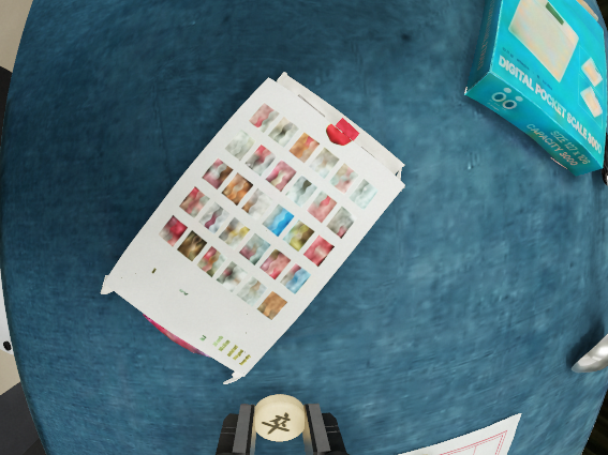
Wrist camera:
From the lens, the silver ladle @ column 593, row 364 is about 15.2 cm away.
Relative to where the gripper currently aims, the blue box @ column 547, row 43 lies 19.9 cm to the right and 22.2 cm up.
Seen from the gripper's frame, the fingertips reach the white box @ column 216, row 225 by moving 3.2 cm to the left, 9.3 cm up and 3.9 cm forward.
